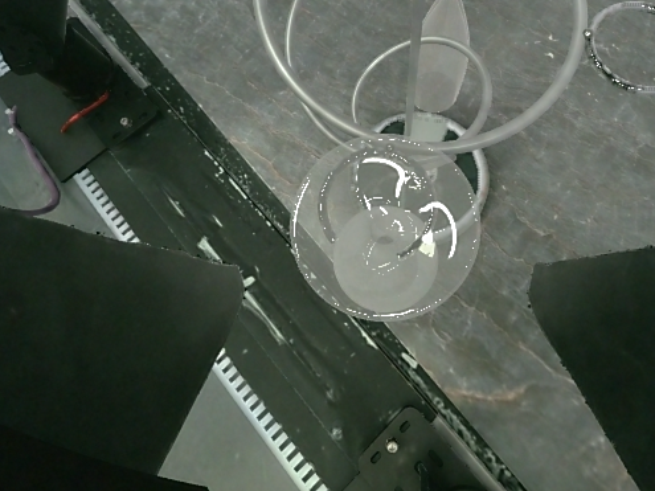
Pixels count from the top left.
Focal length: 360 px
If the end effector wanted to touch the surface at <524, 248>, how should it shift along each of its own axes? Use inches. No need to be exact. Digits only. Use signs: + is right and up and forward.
[6, -6, 9]
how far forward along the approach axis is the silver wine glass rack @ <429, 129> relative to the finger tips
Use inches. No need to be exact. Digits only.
11
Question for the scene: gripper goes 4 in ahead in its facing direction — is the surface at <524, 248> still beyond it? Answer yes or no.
Yes
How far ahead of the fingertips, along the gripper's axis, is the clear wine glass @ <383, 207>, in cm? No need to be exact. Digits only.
4
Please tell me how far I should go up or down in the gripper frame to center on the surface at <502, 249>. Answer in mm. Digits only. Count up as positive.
-149
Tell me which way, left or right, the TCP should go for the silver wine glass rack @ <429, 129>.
right
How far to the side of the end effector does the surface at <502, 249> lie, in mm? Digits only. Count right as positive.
126
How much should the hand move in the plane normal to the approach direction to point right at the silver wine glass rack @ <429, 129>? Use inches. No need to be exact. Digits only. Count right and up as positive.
[2, -2]
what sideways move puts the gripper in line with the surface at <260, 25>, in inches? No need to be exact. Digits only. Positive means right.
-2
